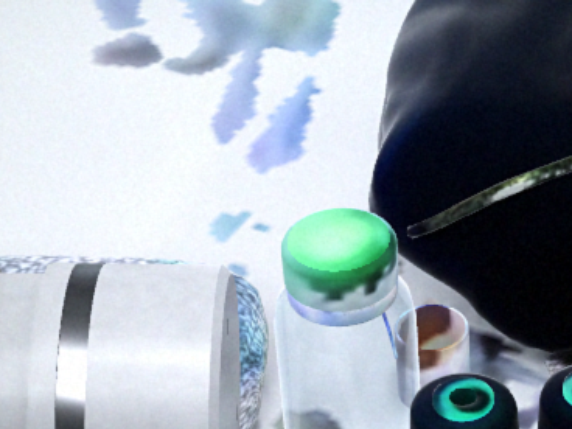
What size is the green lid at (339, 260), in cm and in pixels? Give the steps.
True span ≈ 5.2 cm
Edge pixels: (281, 260), (397, 260)
Span in pixels = 397 − 281 = 116 px
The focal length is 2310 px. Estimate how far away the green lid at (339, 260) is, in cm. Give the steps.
Depth = focal length × true span / span in pixels = 2310 × 5.2 / 116 = 103.6 cm
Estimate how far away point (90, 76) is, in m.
1.45
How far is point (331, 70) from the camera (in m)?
1.44
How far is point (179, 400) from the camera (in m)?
0.49
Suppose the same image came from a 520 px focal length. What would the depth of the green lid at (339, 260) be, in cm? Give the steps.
Depth = focal length × true span / span in pixels = 520 × 5.2 / 116 = 23.3 cm
